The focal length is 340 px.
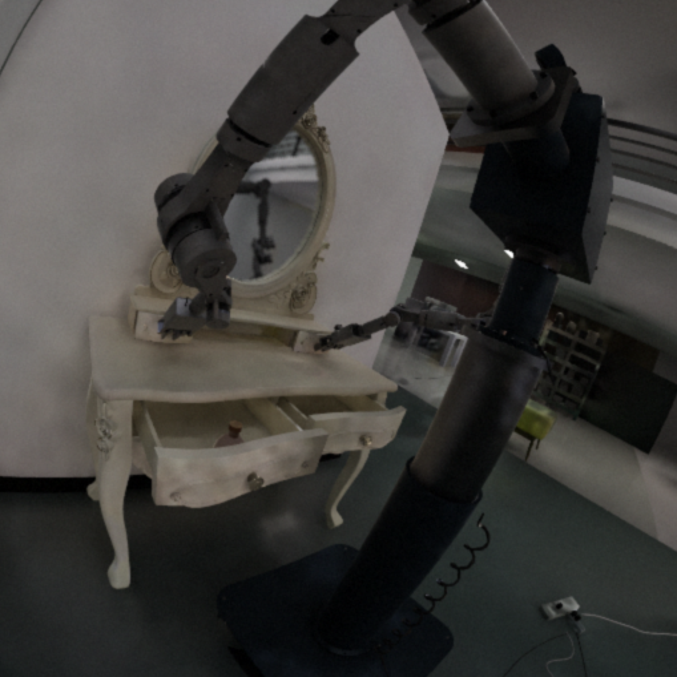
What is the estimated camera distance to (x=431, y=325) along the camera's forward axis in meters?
0.963

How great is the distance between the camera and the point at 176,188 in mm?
308

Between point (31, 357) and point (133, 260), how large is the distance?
1.539 feet

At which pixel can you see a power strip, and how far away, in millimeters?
(561,604), 977 millimeters

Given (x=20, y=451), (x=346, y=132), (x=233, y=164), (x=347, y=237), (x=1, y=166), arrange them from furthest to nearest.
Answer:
(x=347, y=237) → (x=346, y=132) → (x=20, y=451) → (x=1, y=166) → (x=233, y=164)

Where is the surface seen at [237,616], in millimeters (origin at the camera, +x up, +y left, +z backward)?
(-693, 253, -608)

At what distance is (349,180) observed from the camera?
4.212 ft

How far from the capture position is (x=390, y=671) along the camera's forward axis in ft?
1.775

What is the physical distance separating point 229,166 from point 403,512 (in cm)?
55.3

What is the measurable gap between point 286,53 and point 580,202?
1.146ft

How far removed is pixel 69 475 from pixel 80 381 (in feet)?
1.399

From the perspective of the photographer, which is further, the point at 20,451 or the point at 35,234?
the point at 20,451

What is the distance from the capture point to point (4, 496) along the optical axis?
27.78 inches

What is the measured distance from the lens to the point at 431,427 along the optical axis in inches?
20.77

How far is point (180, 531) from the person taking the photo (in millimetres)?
1041

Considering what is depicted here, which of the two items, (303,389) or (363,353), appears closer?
(303,389)

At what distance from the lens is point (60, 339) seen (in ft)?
2.612

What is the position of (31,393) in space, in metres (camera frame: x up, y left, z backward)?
(-0.178, 1.006, -0.762)
